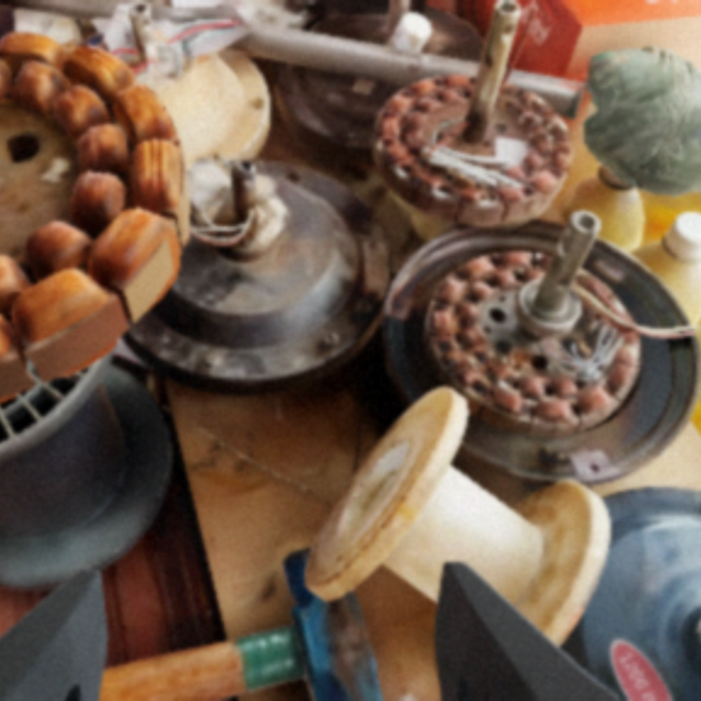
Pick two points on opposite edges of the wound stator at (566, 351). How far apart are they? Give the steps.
True span ≈ 12.0 cm
Edges: (478, 258), (618, 407)
Span in pixels = √((618 − 478)² + (407 − 258)²) = 204 px
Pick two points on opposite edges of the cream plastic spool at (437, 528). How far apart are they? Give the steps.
True span ≈ 13.8 cm
Edges: (355, 473), (576, 621)
Span in pixels = √((576 − 355)² + (621 − 473)²) = 266 px
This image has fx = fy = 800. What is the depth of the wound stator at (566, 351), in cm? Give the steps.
Distance = focal length × true span ÷ span in pixels = 800 × 12.0 ÷ 204 = 47.1 cm
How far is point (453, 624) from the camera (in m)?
0.10
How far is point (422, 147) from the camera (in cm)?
51.7
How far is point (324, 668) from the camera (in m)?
0.41
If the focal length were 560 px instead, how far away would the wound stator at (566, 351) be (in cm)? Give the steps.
Distance = focal length × true span ÷ span in pixels = 560 × 12.0 ÷ 204 = 32.9 cm
